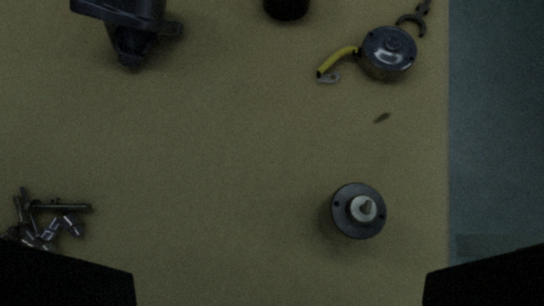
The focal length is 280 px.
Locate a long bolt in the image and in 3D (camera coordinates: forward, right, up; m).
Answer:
(34, 205), at (0.317, -0.266, -0.058)

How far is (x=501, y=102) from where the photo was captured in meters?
1.20

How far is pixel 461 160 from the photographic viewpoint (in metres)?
1.13

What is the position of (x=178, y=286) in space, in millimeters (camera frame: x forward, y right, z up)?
(305, -100, -144)

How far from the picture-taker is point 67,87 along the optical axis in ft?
1.23

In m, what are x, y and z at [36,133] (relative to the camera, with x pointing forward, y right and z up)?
(0.356, -0.296, 0.025)

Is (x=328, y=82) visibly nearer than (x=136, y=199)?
No

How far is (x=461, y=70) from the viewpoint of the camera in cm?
124.8

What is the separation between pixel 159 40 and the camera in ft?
1.30

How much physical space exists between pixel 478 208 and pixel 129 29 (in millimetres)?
1253

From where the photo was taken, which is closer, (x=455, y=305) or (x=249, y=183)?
(x=455, y=305)

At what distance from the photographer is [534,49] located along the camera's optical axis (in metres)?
1.28

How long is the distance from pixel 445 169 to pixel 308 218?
177 millimetres

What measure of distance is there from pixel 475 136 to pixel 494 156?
10.4cm

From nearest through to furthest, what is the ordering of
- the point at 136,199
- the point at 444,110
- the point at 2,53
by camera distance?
1. the point at 136,199
2. the point at 444,110
3. the point at 2,53

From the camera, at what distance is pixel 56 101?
0.37 m

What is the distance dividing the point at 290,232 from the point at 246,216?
53 mm

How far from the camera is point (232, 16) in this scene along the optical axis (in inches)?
16.02
